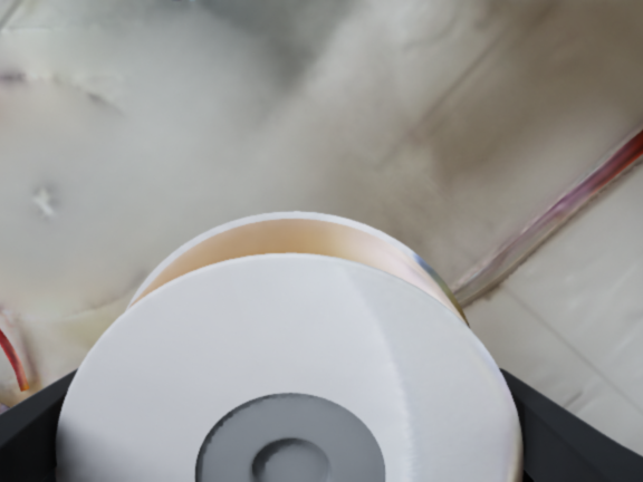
(1) Tell me how far into the scene the ribbon scrap at (541, 223) sits, measured from the camera.
Solution: ~19.7 cm
(2) Depth reading at the spot at (418, 378)?
Solution: ~9.0 cm
(3) How far away does the spot at (226, 288) sit from the point where this was shot?
Solution: ~8.6 cm
(4) What's the depth of the spot at (443, 478) in this frame?
Solution: ~9.4 cm
(5) Has the spot at (136, 466) got more than 5.1 cm of space between it and the camera?
Solution: yep
